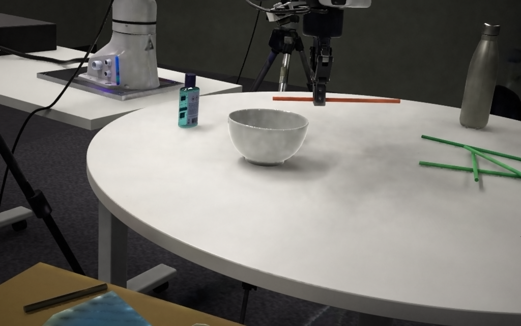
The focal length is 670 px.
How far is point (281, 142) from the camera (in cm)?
118.4
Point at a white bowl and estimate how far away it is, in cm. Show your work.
Pixel: (255, 134)
Endpoints: (230, 137), (304, 137)
Span in pixels = 304 - 230 = 74 px
Physical span: about 13.5 cm
Depth = focal length * physical span / span in pixels = 670 * 13.5 / 74 = 122.2 cm
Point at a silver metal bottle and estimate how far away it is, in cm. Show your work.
Pixel: (479, 100)
Endpoints: (471, 128), (490, 35)
Span in pixels = sqrt((490 - 471)^2 + (128 - 35)^2) = 95 px
Physical span: about 22.6 cm
Depth = focal length * physical span / span in pixels = 670 * 22.6 / 95 = 159.4 cm
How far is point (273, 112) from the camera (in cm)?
131.1
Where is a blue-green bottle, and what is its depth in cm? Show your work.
Pixel: (191, 109)
Endpoints: (187, 128), (189, 87)
Span in pixels = sqrt((189 - 187)^2 + (128 - 87)^2) = 41 px
Physical span: about 8.8 cm
Depth = focal length * physical span / span in pixels = 670 * 8.8 / 41 = 143.8 cm
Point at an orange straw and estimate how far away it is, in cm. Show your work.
Pixel: (327, 99)
Endpoints: (325, 99), (400, 101)
Span in pixels = sqrt((400 - 325)^2 + (101 - 99)^2) = 75 px
Physical span: about 14.2 cm
Depth = focal length * physical span / span in pixels = 670 * 14.2 / 75 = 126.9 cm
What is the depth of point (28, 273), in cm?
78.1
